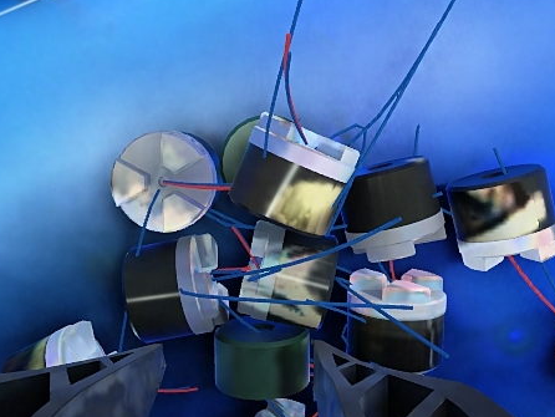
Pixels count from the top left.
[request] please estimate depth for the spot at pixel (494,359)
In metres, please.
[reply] 0.134
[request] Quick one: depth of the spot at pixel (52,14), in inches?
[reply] 5.1
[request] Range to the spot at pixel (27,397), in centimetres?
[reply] 7.8
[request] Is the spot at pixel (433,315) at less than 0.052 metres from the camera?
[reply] nope
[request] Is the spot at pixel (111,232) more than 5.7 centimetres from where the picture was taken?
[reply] yep
